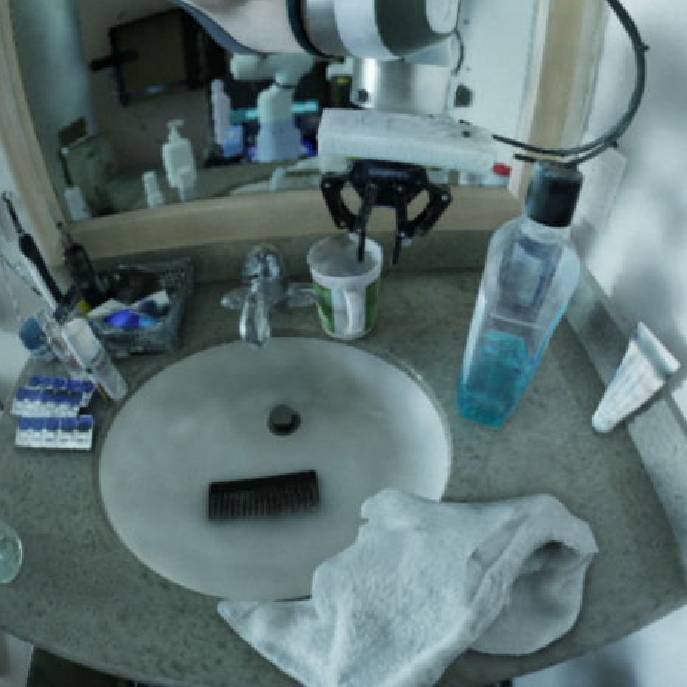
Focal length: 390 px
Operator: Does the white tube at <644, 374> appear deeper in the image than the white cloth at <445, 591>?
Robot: Yes.
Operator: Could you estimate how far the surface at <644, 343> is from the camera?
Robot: 30.1 cm, roughly.
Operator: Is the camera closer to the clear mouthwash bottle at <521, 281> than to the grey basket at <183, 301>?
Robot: Yes.
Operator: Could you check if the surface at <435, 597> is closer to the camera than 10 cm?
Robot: No.
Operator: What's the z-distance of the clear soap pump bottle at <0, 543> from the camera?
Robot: Maybe 26.5 cm.
